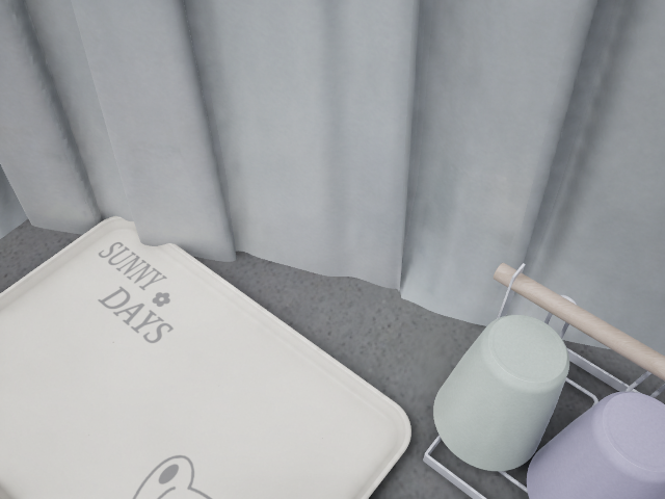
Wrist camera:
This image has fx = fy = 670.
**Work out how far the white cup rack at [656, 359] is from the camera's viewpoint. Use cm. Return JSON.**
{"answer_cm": 41.9}

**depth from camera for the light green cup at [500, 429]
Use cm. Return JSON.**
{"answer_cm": 45.9}

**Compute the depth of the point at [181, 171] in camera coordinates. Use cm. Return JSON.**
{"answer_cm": 57.3}

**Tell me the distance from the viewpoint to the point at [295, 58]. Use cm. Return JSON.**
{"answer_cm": 47.6}

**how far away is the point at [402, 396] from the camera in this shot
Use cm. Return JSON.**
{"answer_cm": 58.3}

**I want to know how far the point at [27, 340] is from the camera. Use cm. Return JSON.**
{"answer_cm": 60.7}

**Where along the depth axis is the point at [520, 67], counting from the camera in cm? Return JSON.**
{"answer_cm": 45.1}

